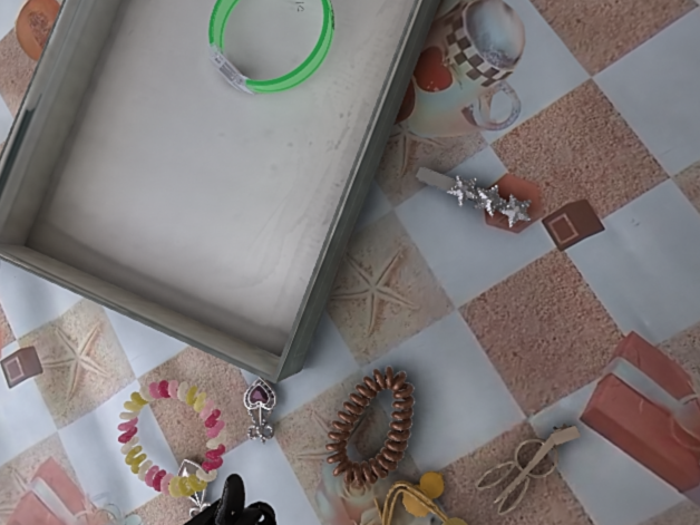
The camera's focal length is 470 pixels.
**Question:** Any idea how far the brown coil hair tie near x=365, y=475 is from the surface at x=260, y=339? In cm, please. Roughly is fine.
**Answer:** 10 cm

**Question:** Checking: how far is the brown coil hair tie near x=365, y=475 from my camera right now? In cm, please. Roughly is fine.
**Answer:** 25 cm

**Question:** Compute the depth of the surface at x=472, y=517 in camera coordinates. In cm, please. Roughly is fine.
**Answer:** 25 cm

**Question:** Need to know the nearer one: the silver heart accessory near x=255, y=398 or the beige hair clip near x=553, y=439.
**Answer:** The beige hair clip

